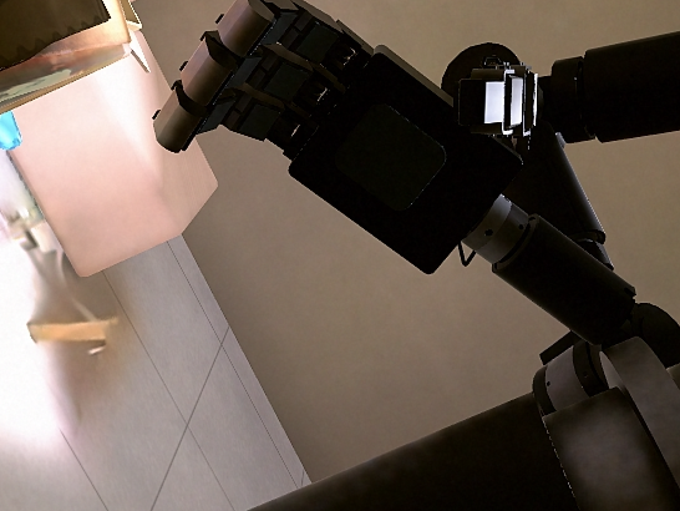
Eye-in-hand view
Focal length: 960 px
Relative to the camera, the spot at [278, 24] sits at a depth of 54.3 centimetres.
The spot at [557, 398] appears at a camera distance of 70.7 centimetres.
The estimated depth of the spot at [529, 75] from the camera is 55.8 centimetres.
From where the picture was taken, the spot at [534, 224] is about 65.1 centimetres away.
